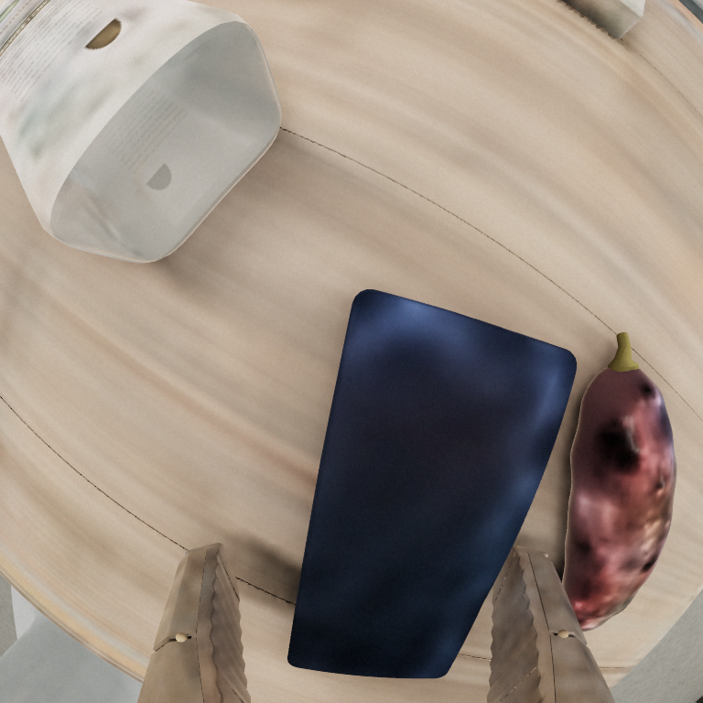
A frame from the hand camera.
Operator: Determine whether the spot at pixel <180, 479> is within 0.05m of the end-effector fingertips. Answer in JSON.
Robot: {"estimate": false}
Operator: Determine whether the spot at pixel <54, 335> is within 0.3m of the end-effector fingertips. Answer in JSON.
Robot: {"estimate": true}
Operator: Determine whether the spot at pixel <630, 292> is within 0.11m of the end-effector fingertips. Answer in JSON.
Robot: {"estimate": false}
